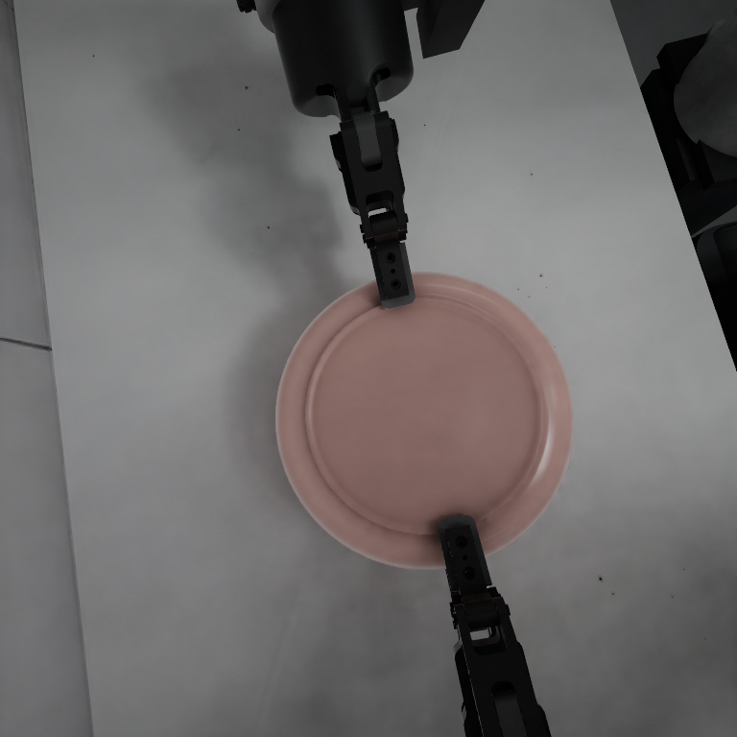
Say which is more distant from the camera: the spot at <302, 257> or the pink plate at <386, 381>. Answer: The spot at <302, 257>.
From where this photo was taken, how far away is the spot at <609, 433>? Answer: The camera is 36.6 cm from the spot at <609, 433>.
Let me know the depth of the spot at <488, 21>. Answer: 42.5 cm or so.
